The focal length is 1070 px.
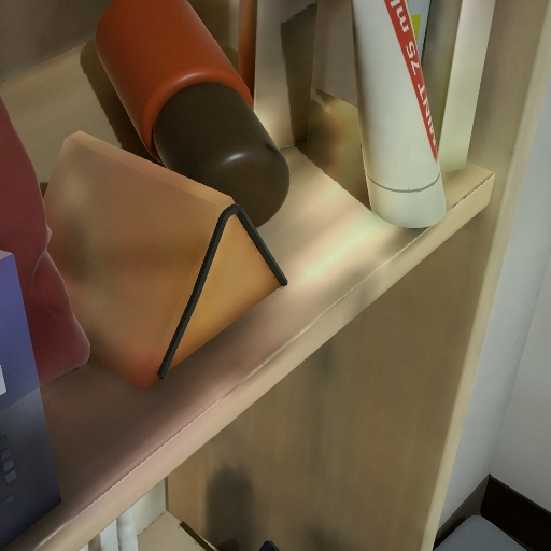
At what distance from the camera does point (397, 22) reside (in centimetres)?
42.6

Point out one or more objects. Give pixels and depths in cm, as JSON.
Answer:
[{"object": "orange triangular pouch", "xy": [170, 255], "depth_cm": 38.6}]

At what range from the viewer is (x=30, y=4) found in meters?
0.556

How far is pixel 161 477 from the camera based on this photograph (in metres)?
0.385

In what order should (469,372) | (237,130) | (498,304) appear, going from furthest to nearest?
(498,304) → (469,372) → (237,130)

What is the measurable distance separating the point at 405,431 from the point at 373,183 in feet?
0.781

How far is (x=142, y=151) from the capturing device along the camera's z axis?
1.682 ft

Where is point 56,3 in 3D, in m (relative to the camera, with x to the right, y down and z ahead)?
(-0.116, -0.144, 0.569)

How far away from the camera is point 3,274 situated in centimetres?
27.8

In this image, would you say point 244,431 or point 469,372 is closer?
point 469,372

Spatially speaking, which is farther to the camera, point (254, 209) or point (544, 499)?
point (544, 499)

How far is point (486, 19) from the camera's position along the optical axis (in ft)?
1.514

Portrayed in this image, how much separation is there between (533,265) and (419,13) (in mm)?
1050

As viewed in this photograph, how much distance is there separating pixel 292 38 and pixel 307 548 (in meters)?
0.452

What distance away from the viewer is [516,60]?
0.478m

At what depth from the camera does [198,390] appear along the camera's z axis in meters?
0.396

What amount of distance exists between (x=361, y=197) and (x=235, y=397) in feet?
0.437

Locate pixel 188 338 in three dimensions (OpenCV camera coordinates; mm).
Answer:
(-33, 24, 403)
